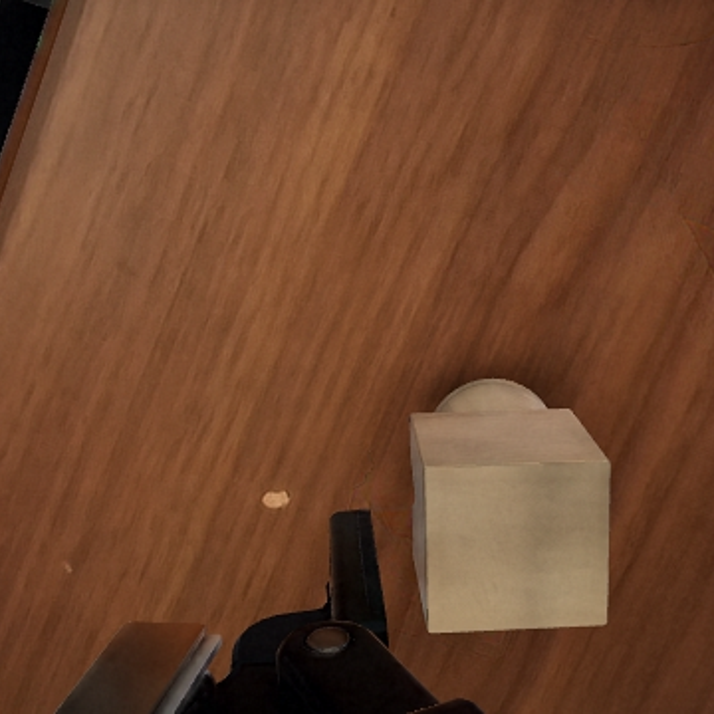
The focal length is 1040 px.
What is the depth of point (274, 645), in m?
0.13
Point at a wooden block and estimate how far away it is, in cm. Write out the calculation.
Location: (528, 562)
Opposite edges: (508, 410), (515, 628)
Apparent size = √((515 - 508)² + (628 - 410)²) = 218 px
Real size ≈ 3.9 cm
Depth = focal length · real size / apparent size = 1040 · 3.9 / 218 = 18.6 cm
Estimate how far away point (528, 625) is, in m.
0.17
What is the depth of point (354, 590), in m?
0.13
